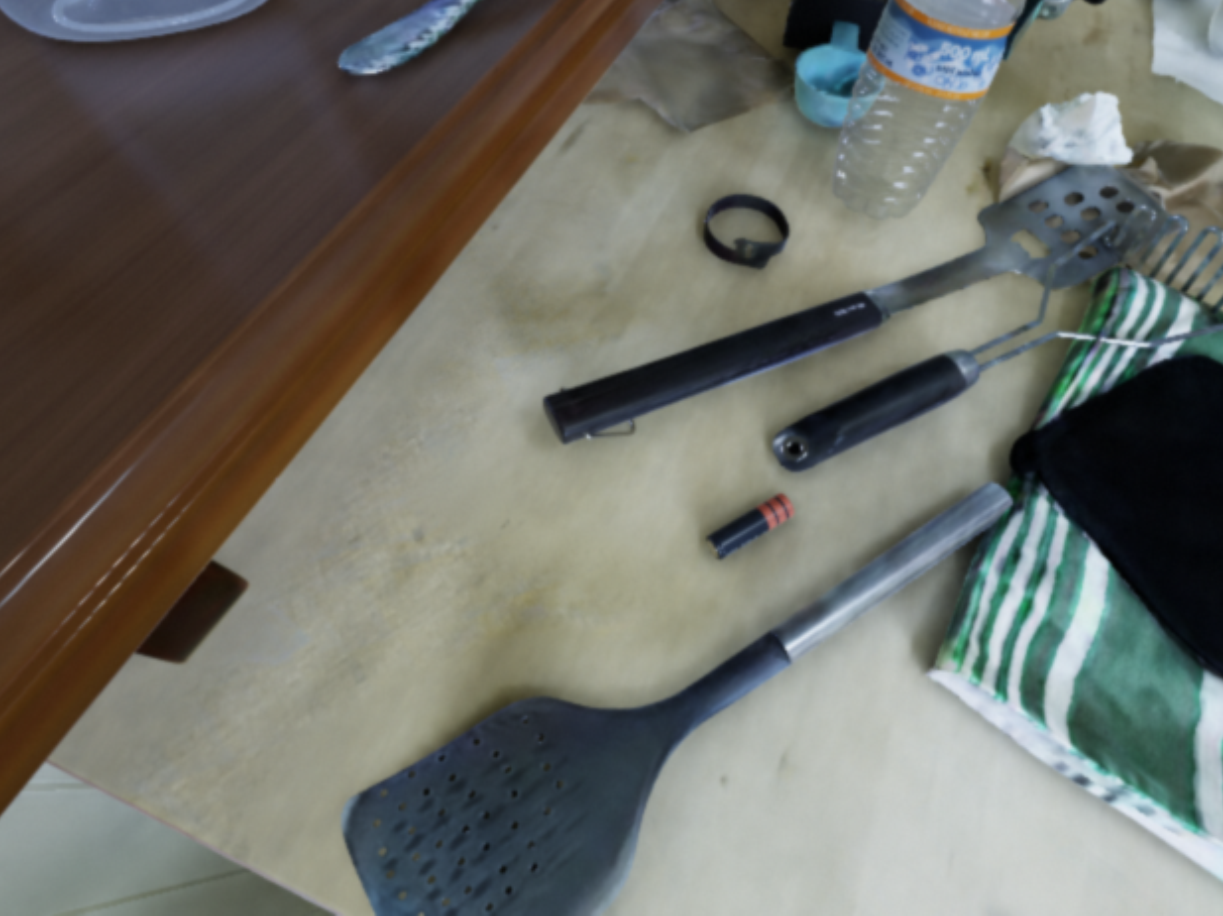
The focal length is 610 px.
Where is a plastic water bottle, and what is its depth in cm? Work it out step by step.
Position in the image: (914, 119)
Edge pixels: (866, 57), (978, 103)
Apparent size = sqrt((978 - 866)**2 + (103 - 57)**2) = 121 px
Actual size ~ 7.2 cm
Depth = focal length * actual size / apparent size = 610 * 7.2 / 121 = 36.3 cm
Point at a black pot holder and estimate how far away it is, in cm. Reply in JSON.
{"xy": [1196, 464], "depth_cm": 34.0}
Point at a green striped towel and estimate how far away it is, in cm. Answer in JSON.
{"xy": [1025, 641], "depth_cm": 29.3}
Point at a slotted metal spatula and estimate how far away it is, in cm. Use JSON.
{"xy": [573, 413], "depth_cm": 31.4}
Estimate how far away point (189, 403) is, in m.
0.173
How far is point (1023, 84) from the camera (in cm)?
55.3
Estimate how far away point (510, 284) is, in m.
0.404
